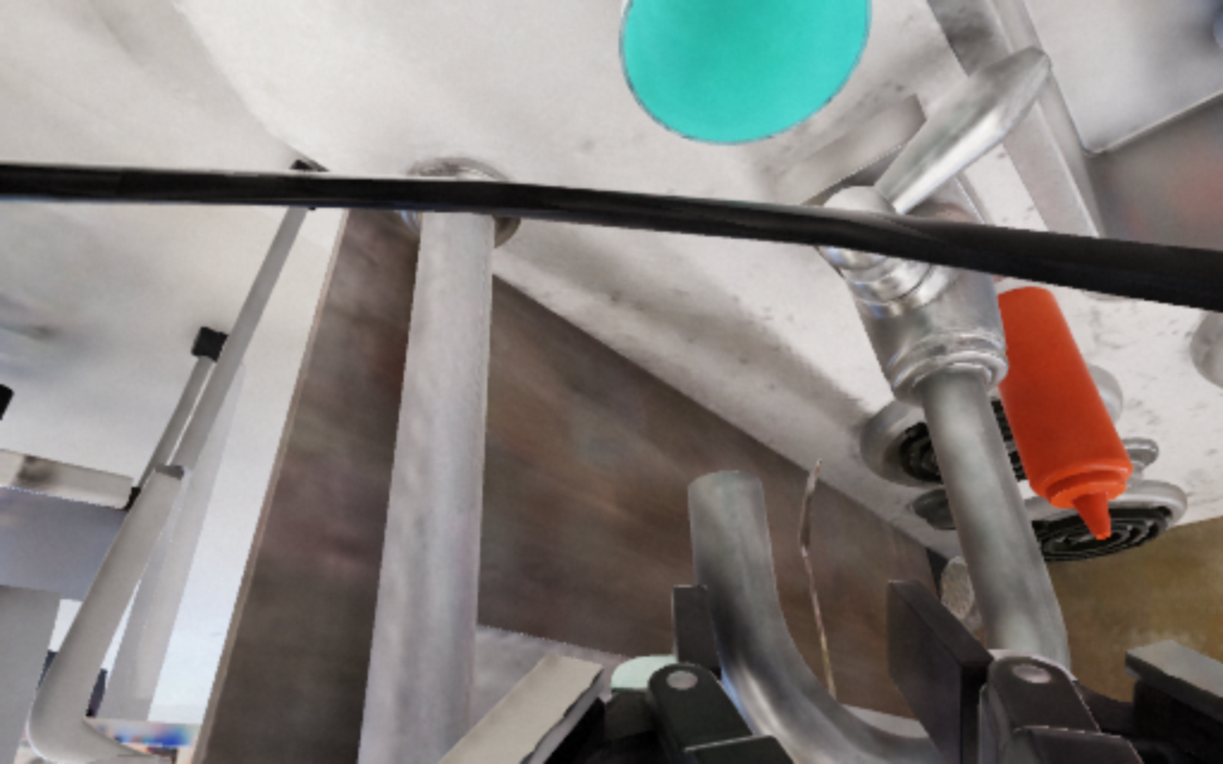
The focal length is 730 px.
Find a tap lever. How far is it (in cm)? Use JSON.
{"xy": [954, 127], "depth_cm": 19.8}
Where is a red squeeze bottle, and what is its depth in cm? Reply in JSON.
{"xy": [1035, 383], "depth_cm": 28.8}
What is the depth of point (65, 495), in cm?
66.6
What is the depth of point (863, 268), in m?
0.216
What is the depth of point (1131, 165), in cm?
32.5
